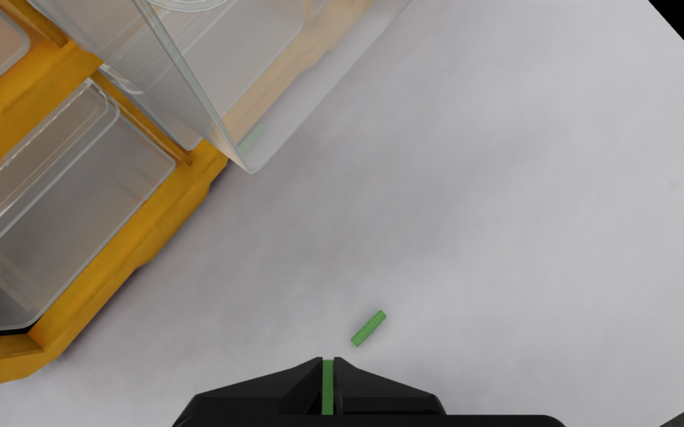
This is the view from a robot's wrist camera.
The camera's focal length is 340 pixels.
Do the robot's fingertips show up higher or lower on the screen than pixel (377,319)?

Lower.

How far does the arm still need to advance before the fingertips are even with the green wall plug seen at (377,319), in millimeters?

58 mm.

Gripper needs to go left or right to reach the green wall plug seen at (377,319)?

Right.

